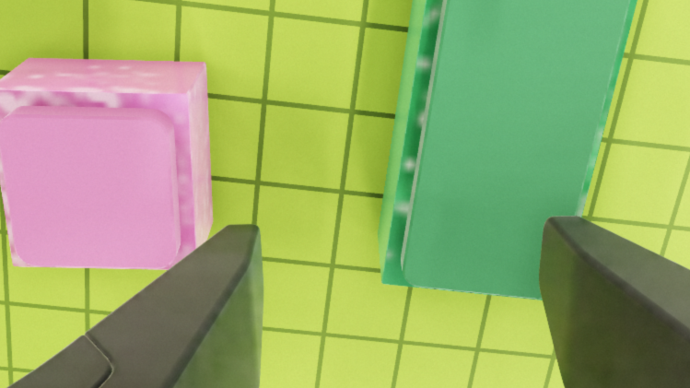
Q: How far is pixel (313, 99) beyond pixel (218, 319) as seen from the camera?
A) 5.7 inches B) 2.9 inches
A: B
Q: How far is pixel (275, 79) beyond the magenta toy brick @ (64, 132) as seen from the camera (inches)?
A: 0.8 inches
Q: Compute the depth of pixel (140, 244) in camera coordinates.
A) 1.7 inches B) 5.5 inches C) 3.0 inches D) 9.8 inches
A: B
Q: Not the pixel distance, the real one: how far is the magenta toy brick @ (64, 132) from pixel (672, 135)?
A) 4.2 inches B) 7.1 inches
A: A
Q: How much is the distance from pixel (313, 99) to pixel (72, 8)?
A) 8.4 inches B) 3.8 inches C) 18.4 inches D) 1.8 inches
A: D
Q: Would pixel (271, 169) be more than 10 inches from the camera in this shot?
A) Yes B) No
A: B
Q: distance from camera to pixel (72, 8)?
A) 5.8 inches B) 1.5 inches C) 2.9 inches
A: A
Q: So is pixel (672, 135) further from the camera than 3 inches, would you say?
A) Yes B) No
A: A
